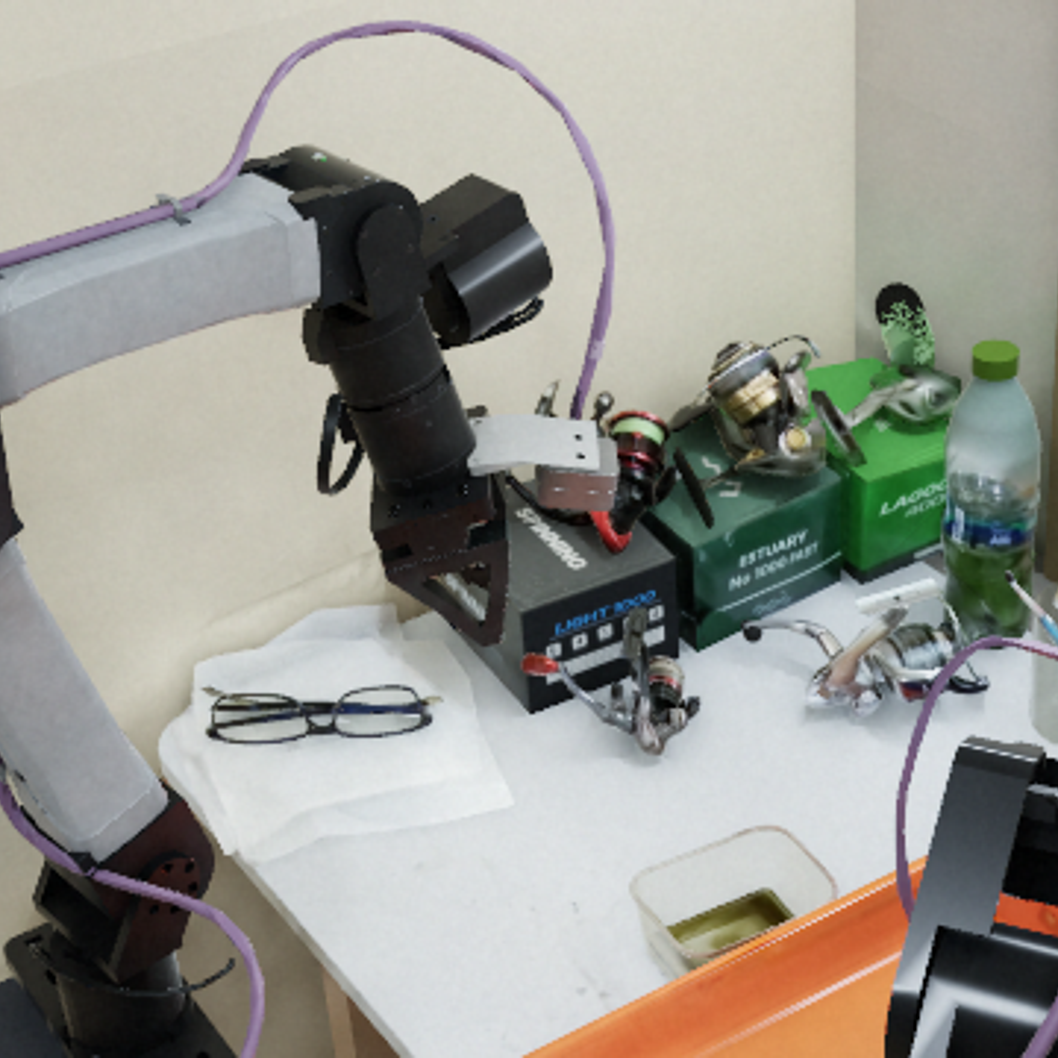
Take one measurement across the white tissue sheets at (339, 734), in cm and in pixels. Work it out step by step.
Physical size ~ 19.5 cm
Edges: (194, 788), (469, 687)
Size in pixels = sqrt((469 - 194)**2 + (788 - 687)**2) = 293 px
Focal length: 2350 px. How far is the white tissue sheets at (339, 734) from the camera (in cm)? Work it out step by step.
Distance from the camera = focal length * physical size / size in pixels = 2350 * 19.5 / 293 = 156.4 cm
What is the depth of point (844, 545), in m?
1.688
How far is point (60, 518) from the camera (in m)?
1.476
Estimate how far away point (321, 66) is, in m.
1.448
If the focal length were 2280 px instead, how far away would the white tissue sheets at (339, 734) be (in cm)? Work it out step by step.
Distance from the camera = focal length * physical size / size in pixels = 2280 * 19.5 / 293 = 151.7 cm
